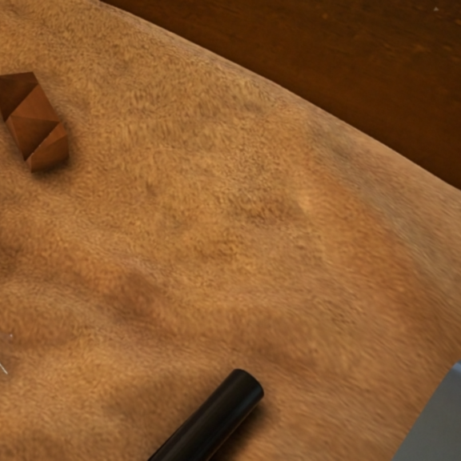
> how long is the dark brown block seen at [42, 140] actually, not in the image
0.054 m
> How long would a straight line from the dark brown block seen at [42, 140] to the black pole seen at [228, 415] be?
0.179 m
